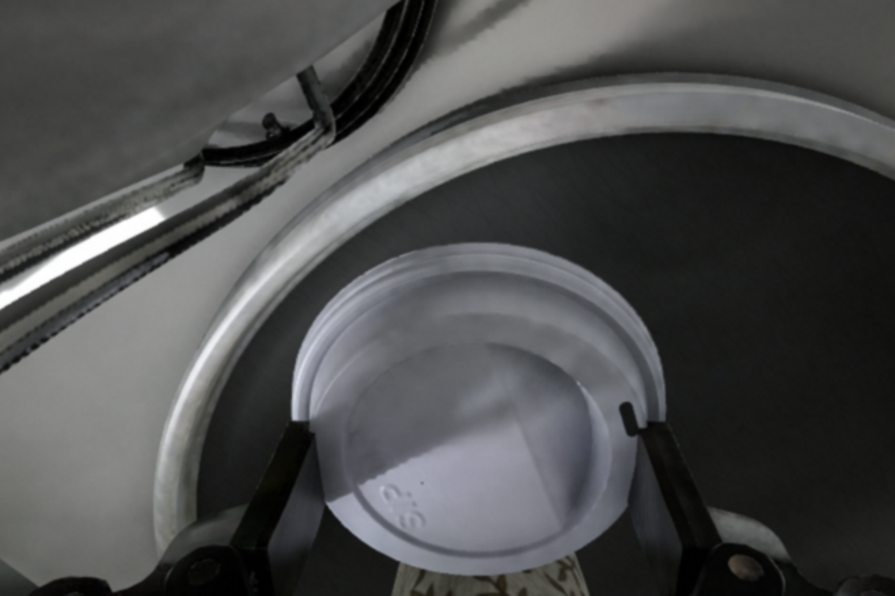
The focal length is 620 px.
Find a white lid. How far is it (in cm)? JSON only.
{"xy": [452, 374], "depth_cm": 13.1}
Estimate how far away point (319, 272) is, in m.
0.25
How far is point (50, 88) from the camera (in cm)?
6.0
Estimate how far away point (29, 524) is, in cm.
32.6
